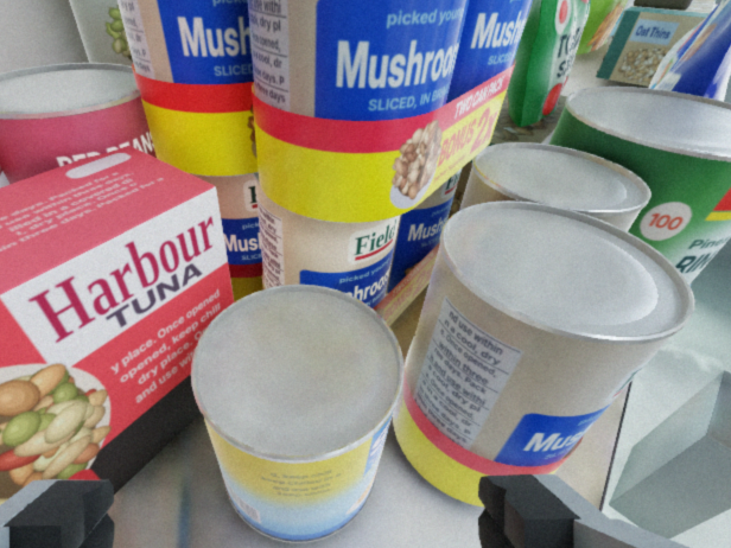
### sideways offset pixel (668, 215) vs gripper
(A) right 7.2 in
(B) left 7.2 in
A

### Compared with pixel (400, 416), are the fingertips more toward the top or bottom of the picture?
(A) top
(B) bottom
B

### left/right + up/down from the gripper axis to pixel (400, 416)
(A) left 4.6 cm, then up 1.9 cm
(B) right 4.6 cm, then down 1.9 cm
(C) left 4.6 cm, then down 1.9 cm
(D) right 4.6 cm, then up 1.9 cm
B

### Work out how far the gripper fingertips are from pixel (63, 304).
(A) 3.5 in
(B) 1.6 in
A

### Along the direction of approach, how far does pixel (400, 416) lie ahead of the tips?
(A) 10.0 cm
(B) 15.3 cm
A

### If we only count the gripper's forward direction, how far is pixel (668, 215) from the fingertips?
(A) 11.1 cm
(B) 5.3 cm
A

